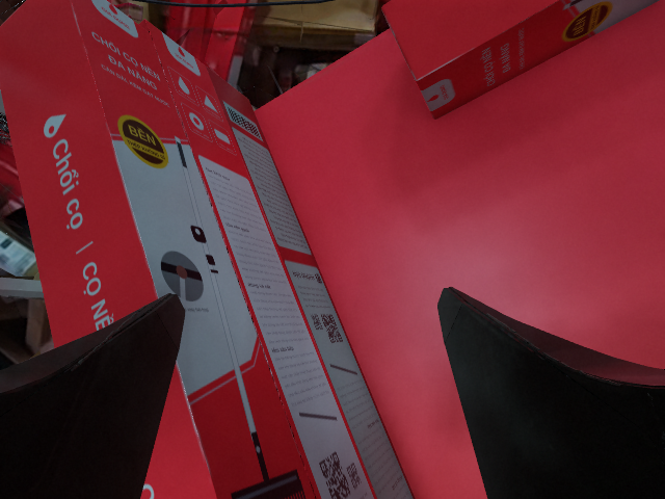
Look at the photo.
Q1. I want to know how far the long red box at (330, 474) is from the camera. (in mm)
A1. 290 millimeters

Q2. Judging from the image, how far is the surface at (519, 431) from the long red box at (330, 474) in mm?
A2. 223 millimeters

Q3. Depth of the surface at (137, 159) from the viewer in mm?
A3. 274 millimeters

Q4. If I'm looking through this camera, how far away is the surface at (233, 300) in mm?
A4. 290 millimeters

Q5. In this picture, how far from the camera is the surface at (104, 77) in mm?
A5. 285 millimeters

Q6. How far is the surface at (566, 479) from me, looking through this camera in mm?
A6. 81 millimeters

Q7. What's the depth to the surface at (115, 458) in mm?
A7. 105 millimeters

